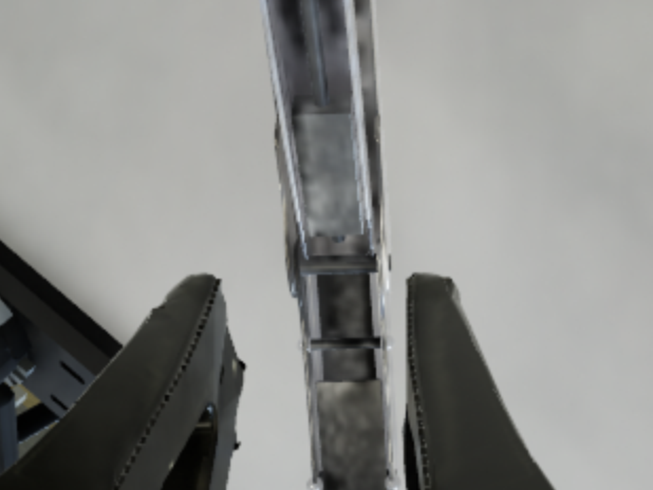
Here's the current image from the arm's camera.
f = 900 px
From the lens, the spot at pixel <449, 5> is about 206 millimetres away.
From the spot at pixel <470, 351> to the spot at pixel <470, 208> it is 158 millimetres.
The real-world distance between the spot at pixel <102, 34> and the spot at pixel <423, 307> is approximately 223 millimetres.
